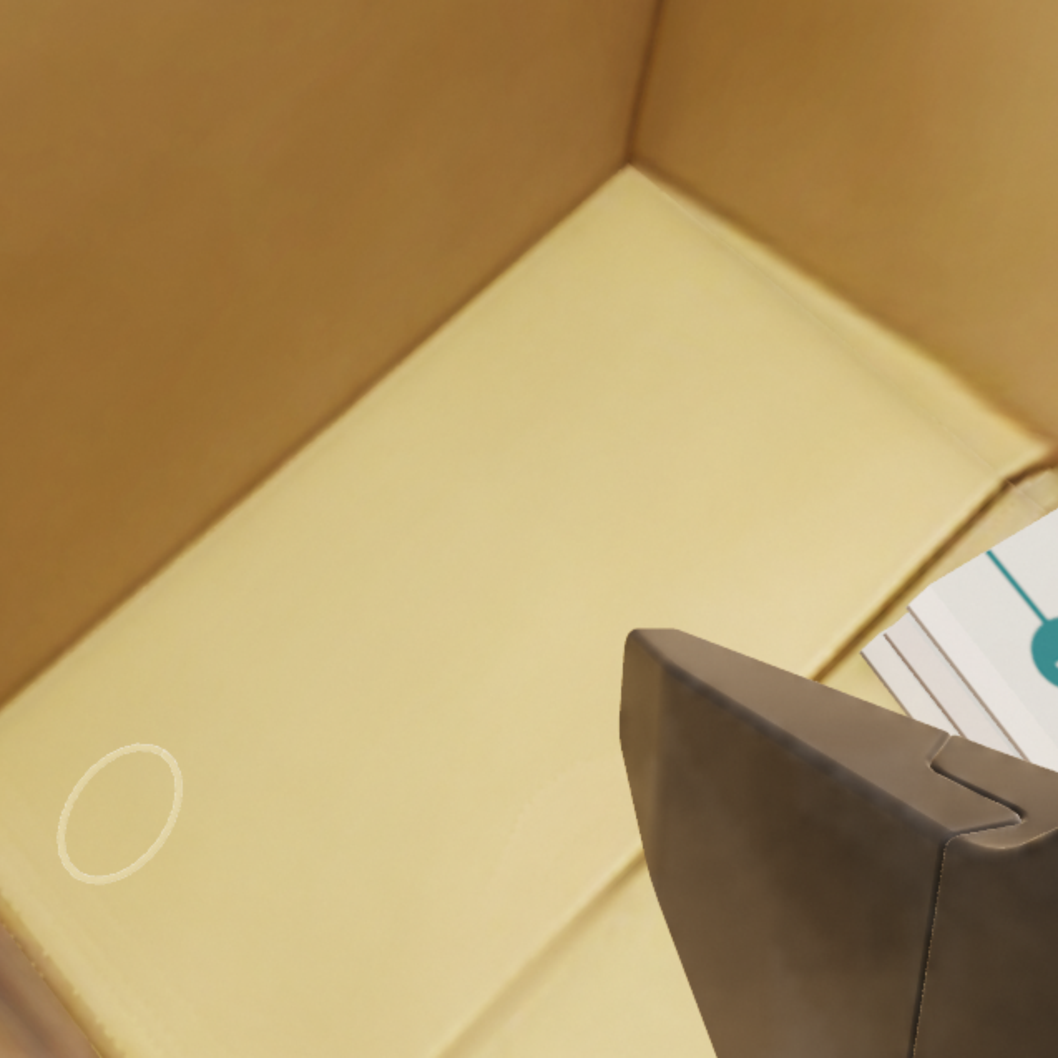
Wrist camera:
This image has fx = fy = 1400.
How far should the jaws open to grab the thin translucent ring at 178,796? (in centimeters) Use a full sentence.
The thin translucent ring at 178,796 is approximately 4.1cm in width.

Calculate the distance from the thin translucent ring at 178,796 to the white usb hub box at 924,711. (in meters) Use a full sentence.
The straight-line distance between the thin translucent ring at 178,796 and the white usb hub box at 924,711 is 0.205m.

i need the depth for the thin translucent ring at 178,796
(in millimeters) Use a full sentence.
The range from the camera to the thin translucent ring at 178,796 is 387mm.

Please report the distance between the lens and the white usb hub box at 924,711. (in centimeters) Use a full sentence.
The white usb hub box at 924,711 sits 38.1cm from the camera.

